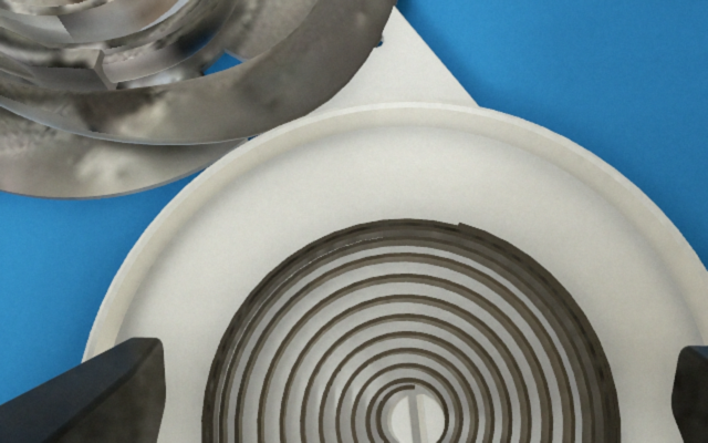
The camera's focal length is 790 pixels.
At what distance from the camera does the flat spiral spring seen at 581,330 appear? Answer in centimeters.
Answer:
roughly 13.2 centimeters
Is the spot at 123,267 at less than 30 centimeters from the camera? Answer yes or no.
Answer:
yes
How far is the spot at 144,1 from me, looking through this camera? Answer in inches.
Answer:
roughly 5.5 inches
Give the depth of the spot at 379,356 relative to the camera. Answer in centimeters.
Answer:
roughly 12.9 centimeters
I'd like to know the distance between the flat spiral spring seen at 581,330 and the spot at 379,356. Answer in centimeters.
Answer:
roughly 3.4 centimeters
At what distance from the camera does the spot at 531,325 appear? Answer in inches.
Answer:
roughly 5.3 inches
